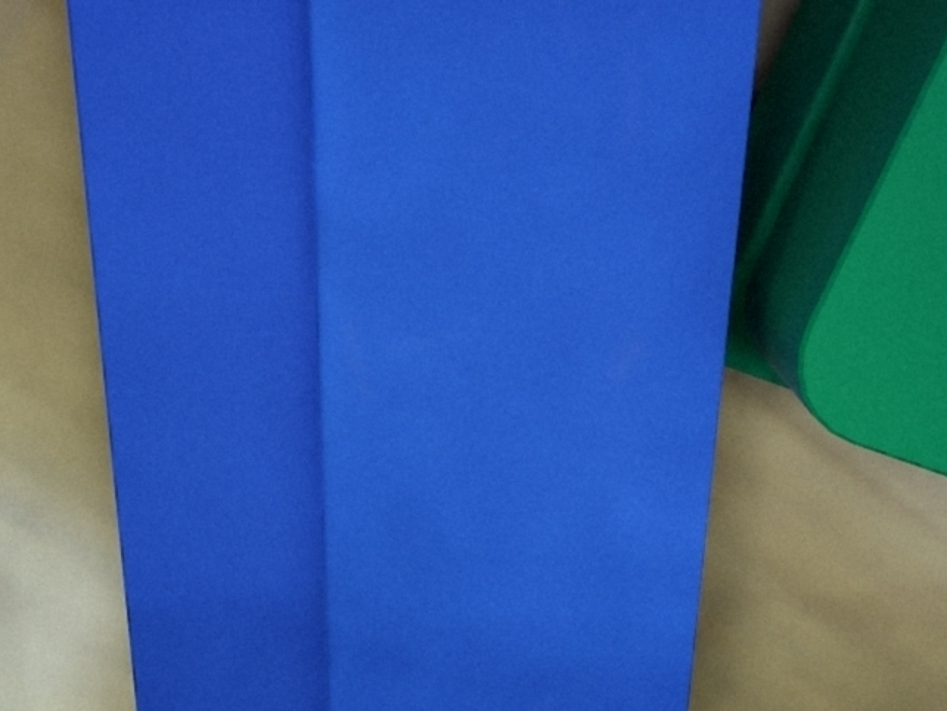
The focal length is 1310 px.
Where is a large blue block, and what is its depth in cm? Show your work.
Location: (322, 586)
Edge pixels: (108, 418), (718, 418)
Apparent size = 718 - 108 = 610 px
True size ≈ 5.8 cm
Depth = focal length · true size / apparent size = 1310 · 5.8 / 610 = 12.5 cm
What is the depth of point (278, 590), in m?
0.133
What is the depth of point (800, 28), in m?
0.134
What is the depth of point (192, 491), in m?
0.128
